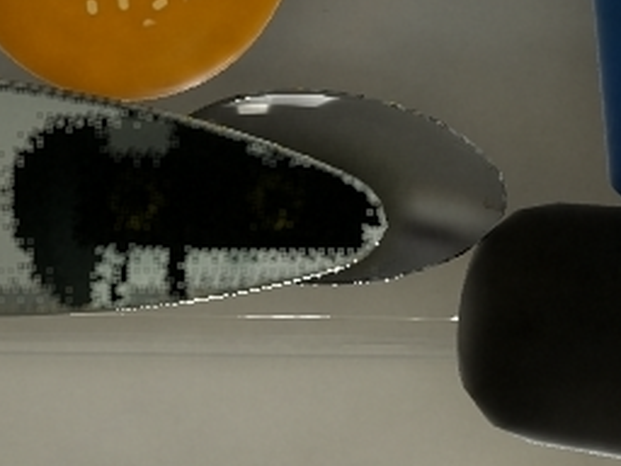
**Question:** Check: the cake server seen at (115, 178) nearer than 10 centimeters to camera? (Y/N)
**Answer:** N

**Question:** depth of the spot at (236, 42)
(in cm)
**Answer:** It's about 18.4 centimeters away.

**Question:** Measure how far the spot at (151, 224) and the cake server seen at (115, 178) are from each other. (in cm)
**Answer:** Just about 1.1 centimeters.

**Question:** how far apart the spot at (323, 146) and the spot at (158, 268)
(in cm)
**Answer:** Roughly 4.1 centimeters in a straight line.

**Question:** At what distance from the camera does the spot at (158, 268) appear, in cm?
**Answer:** Looks like 19.8 centimeters.

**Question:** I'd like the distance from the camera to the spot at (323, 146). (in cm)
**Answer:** Depth: 20.6 centimeters.

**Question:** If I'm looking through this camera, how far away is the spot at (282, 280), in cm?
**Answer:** Approximately 20.1 centimeters.

